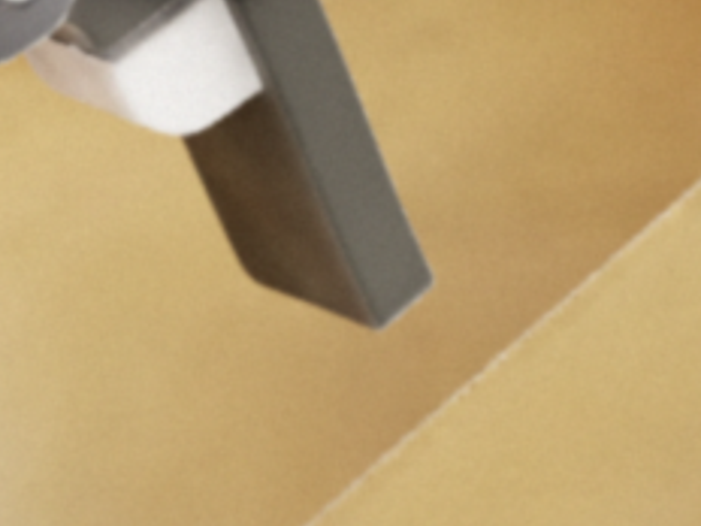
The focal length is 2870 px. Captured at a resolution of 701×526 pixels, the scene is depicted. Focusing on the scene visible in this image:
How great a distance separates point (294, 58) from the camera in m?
0.239

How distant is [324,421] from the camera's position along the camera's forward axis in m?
1.152

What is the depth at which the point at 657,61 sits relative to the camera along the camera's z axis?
1.258 metres

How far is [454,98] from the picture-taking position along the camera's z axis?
49.10 inches

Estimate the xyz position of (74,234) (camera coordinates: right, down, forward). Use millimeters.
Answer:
(-117, -12, 1216)

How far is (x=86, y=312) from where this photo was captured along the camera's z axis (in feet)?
3.912

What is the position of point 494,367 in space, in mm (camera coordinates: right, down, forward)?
(44, 32, 885)

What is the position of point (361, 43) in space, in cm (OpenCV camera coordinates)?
(0.5, -9.7, 126.9)

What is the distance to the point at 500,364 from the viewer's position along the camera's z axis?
2.908 feet

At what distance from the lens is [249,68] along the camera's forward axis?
9.42 inches

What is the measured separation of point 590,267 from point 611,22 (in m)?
0.137

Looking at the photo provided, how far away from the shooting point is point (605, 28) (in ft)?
4.170

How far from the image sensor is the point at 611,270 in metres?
0.903
